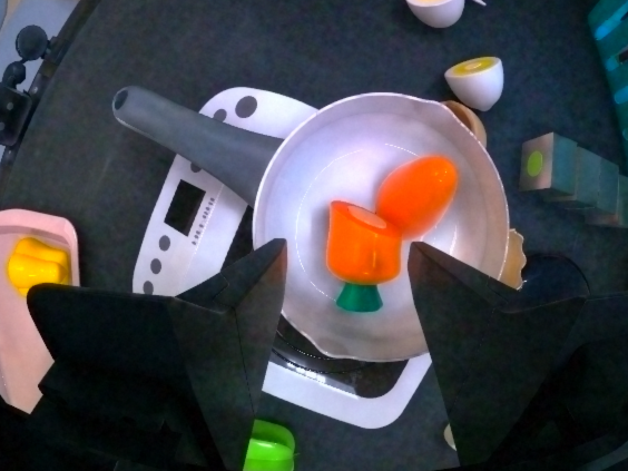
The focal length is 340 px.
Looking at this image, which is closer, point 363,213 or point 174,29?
point 363,213

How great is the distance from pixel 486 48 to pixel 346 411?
26.2 centimetres

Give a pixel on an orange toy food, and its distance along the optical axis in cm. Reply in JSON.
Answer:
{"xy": [359, 249], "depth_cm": 13.3}

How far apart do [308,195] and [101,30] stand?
225 millimetres

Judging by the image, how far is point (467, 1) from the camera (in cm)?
19.4

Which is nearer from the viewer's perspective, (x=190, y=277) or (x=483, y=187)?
(x=483, y=187)

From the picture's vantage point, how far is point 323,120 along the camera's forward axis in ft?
0.47

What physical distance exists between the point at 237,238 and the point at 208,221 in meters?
0.02

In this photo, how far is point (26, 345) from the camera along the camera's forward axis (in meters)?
0.21

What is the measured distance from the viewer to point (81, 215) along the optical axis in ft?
0.67

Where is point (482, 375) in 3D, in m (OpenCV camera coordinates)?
(0.036, 0.030, 0.062)

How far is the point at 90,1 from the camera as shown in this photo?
0.643ft

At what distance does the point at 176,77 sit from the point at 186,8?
60mm

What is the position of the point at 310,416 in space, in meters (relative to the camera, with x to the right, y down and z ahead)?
(-0.003, 0.126, 0.209)

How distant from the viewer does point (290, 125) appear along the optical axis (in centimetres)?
16.7

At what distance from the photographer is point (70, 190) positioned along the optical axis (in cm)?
20.3

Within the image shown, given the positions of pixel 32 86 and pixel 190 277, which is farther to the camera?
pixel 32 86

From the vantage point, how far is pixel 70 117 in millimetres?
200
